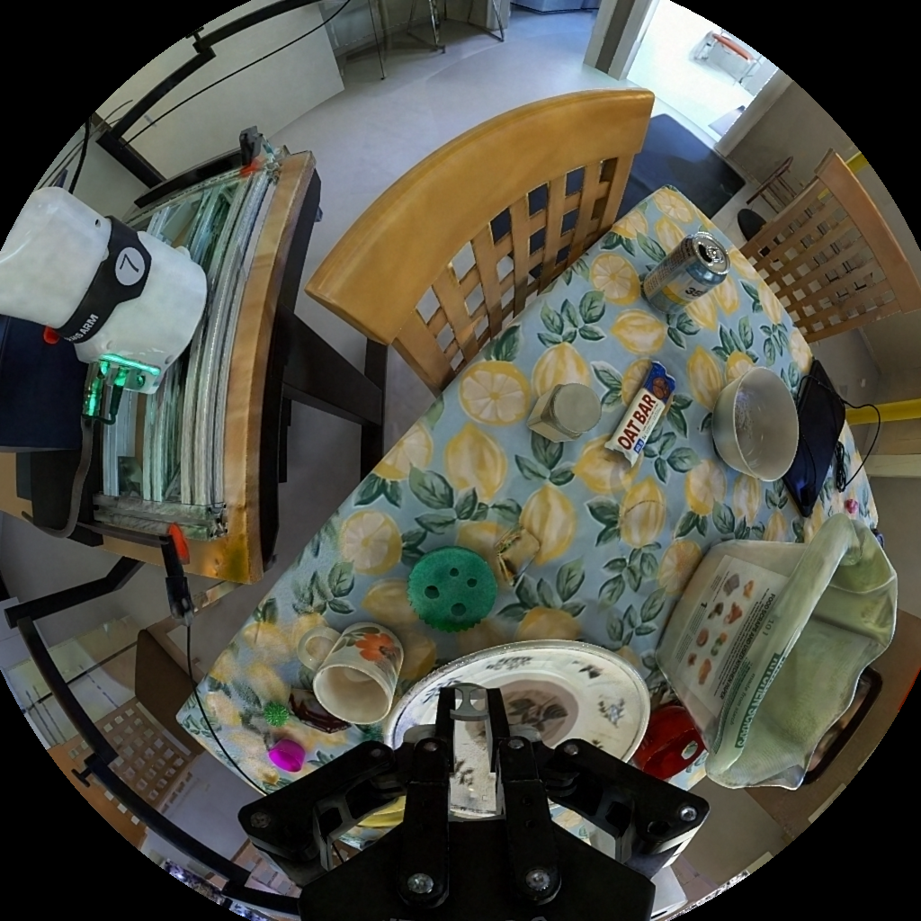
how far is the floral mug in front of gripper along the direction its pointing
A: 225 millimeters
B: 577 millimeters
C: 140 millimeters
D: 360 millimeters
A
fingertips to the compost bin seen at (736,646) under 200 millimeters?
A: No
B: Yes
A
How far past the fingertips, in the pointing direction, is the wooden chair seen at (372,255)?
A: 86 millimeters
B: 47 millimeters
B
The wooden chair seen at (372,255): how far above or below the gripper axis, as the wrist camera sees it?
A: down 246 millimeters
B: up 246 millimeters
B
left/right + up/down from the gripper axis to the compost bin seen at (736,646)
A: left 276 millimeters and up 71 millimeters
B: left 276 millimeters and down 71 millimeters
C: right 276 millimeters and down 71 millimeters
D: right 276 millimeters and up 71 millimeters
C
